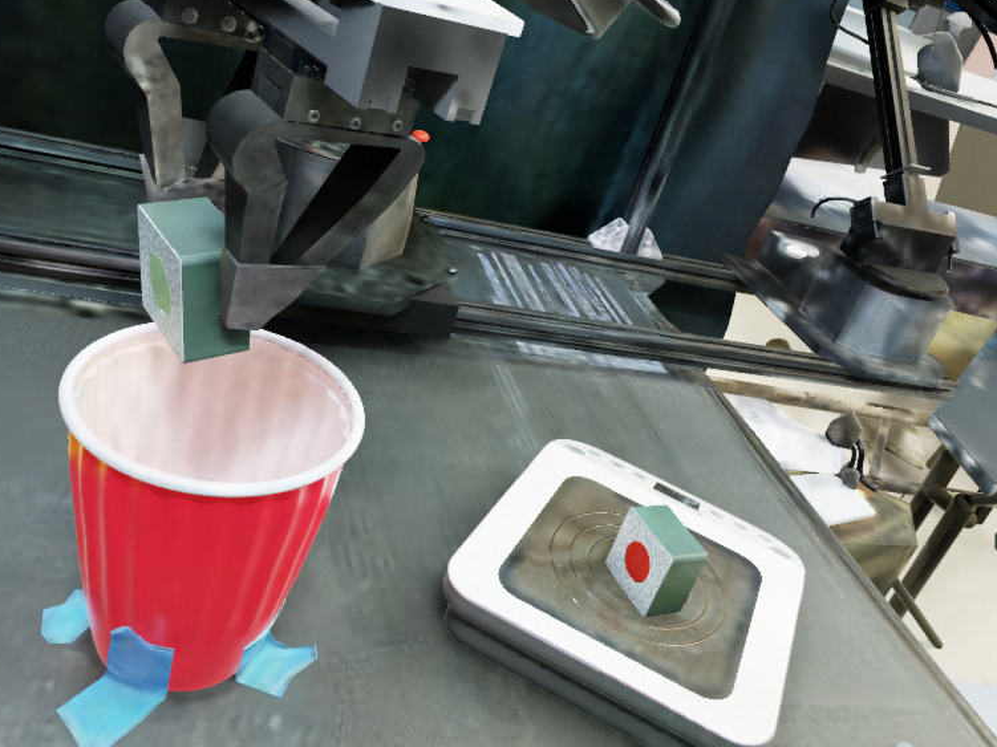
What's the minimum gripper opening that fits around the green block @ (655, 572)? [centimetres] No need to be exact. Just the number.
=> 4
